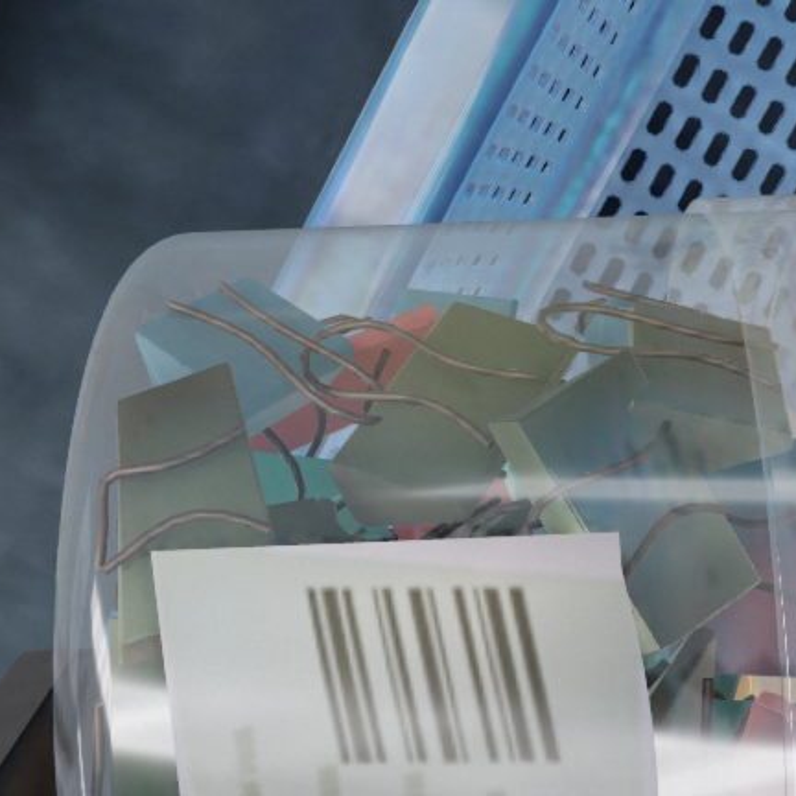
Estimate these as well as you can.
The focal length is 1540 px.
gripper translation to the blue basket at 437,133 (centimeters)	left: 1 / up: 5 / forward: 11
